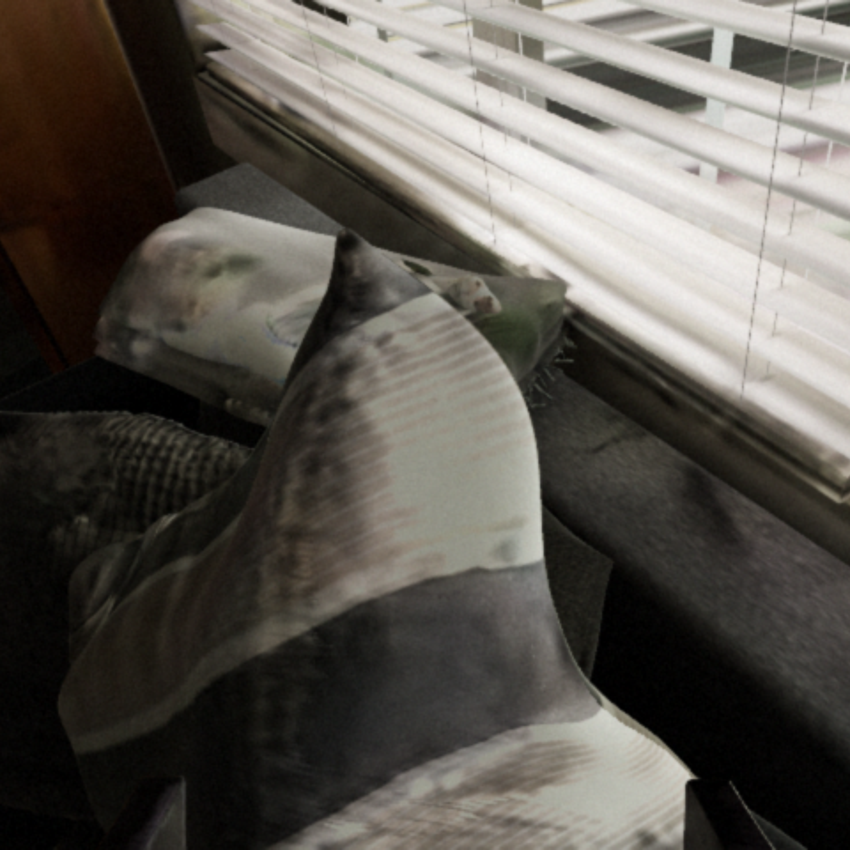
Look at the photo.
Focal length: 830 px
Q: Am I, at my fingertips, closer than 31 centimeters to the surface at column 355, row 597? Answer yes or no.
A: Yes.
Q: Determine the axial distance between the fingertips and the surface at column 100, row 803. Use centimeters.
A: 29.1
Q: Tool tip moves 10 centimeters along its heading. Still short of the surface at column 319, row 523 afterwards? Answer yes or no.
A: Yes.
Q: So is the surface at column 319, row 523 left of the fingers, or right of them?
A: left
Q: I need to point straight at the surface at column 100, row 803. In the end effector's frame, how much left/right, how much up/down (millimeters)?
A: left 193 / down 192
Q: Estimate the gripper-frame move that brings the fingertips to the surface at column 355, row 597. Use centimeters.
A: left 3.1 / down 2.1 / forward 15.6
